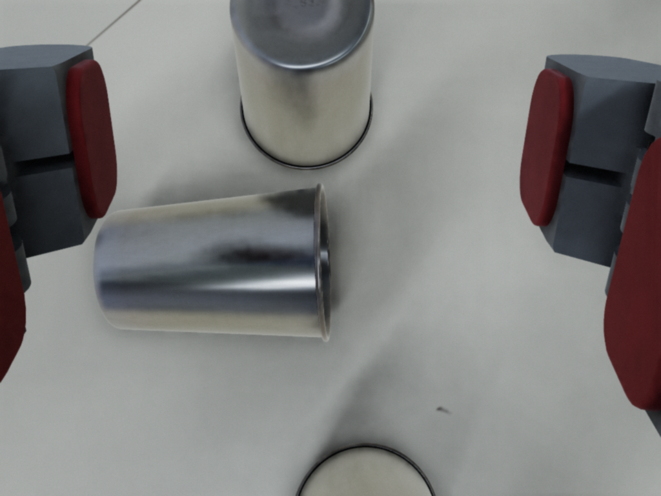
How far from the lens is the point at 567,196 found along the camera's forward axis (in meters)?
0.11

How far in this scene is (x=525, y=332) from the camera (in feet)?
0.82

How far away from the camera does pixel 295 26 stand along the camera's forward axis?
18.0cm

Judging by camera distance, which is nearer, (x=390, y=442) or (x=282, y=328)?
(x=282, y=328)

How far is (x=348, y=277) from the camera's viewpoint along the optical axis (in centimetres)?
25.1

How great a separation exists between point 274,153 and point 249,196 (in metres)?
0.04

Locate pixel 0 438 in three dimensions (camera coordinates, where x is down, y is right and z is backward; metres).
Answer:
(0.079, -0.137, -0.237)

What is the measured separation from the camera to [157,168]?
257 mm

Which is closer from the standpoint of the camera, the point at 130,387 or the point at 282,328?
the point at 282,328

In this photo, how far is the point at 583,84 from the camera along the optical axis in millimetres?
102

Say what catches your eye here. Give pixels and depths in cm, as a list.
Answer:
- silver cup (235, 270): 19.6 cm

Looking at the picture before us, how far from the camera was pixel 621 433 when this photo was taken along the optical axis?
243mm

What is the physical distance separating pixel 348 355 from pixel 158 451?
0.09 meters

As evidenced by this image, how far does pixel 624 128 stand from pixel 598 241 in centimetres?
2.1

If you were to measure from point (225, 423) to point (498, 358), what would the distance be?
0.12m

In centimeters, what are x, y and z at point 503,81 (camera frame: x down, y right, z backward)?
(-7.8, 8.1, -26.7)

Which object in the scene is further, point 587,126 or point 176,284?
point 176,284

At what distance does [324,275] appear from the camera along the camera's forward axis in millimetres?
249
